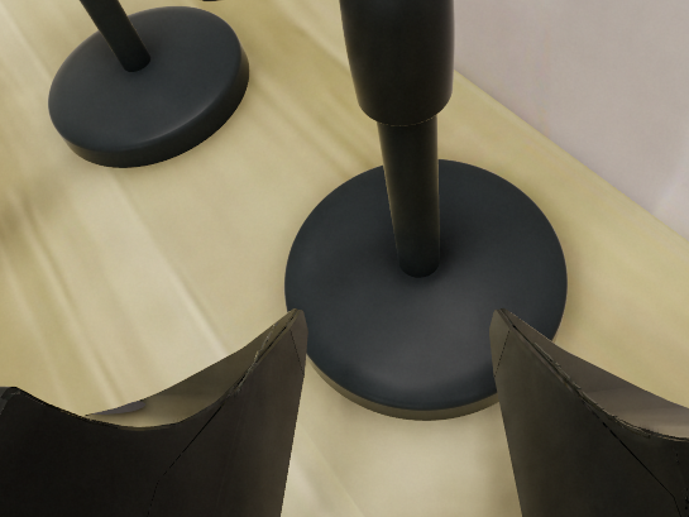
**Question:** Which one is closer up, the point at 319,27 or the point at 91,229?
**Answer:** the point at 91,229

**Question:** Work out how far the point at 666,334 is from the camera's viewpoint. Measure in inches.
**Answer:** ~8.1 inches

**Question:** Let me know whether the point at 336,277 is farther from the camera than 10 inches. (Y/N)
**Answer:** N

**Question:** Identify the one closer to the camera: the point at 567,406 or the point at 381,283.
**Answer:** the point at 567,406

**Question:** How far is the point at 639,225 from me, looking through this camera? Measure in inches.
**Answer:** ~9.0 inches

**Question:** Give an estimate of the distance between the point at 381,283 and the point at 666,334. Measure in inches.
**Answer:** ~4.3 inches

